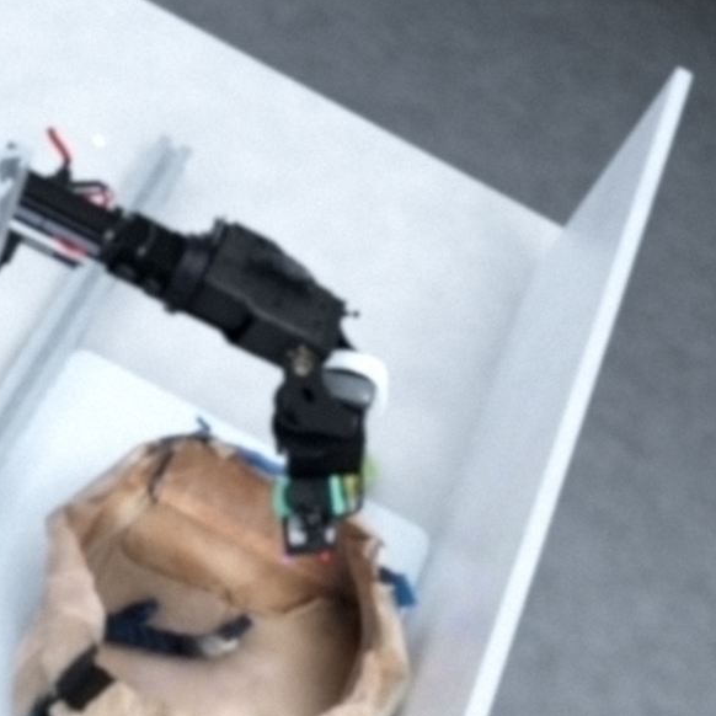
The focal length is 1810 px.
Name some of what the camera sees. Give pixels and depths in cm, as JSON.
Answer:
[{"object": "dark blue rope toy", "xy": [122, 625], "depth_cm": 121.3}]

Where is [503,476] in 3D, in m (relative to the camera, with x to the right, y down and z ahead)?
(0.100, 0.082, 1.242)

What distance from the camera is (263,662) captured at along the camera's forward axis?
126.1 cm

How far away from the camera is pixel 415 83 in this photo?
283.5cm

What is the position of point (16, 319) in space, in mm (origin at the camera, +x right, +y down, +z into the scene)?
(-259, -29, 1367)

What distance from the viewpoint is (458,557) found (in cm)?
125.1

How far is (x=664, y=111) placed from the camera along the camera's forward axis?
1369mm

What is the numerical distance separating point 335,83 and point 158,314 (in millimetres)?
1407

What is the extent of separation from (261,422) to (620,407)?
1274 mm

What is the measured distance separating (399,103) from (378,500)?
1.489 metres

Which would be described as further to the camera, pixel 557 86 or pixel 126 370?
pixel 557 86

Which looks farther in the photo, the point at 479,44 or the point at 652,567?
the point at 479,44

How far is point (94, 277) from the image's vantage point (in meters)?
1.389

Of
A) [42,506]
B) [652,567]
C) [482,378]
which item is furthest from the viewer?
[652,567]

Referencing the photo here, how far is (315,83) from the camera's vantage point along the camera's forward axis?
275.2cm

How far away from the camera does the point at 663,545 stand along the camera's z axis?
2.464m

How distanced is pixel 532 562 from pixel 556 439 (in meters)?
0.098

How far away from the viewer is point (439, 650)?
115.0cm
